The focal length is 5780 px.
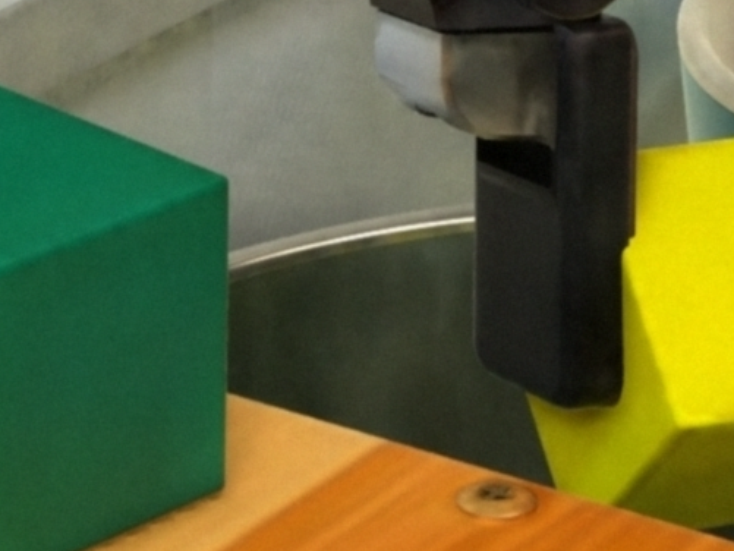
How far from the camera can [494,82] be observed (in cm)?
54.4

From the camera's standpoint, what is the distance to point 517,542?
0.48 m

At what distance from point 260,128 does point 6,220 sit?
7.11 inches

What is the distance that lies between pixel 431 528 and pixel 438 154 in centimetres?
20.2

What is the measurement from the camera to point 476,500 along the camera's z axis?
1.604 feet

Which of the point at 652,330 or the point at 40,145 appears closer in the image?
the point at 40,145

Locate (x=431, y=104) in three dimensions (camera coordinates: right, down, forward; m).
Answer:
(0.006, -0.016, 0.547)

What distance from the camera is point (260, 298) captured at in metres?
0.64

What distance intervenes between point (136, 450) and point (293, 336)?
16.1 centimetres

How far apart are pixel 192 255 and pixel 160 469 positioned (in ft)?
0.06

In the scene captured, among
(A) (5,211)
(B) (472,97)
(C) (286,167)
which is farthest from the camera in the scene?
(C) (286,167)

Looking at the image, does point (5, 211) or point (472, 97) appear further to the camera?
point (472, 97)

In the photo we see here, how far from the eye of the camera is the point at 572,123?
54.6cm

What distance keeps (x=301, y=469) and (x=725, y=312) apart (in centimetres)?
6.9

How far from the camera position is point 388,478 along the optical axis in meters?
0.49

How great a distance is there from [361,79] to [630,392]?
12.1 cm

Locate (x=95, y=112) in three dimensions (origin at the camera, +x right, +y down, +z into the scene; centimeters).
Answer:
(-2.9, -1.8, 62.0)

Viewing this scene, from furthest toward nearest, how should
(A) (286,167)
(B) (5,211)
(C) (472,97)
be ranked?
(A) (286,167) → (C) (472,97) → (B) (5,211)

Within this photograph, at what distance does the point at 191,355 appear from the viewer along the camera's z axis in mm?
483

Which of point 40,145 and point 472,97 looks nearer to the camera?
point 40,145

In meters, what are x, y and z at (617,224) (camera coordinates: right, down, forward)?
(0.024, -0.005, 0.550)

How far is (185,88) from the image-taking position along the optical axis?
634mm

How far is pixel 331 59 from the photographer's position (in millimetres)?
659
